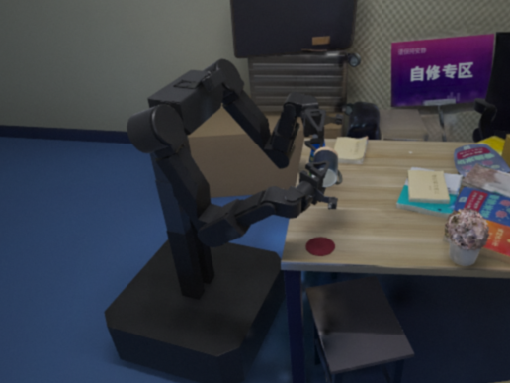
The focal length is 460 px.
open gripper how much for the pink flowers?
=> 0.12 m.
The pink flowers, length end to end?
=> 0.18 m.
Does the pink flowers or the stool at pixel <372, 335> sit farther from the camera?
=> The stool.
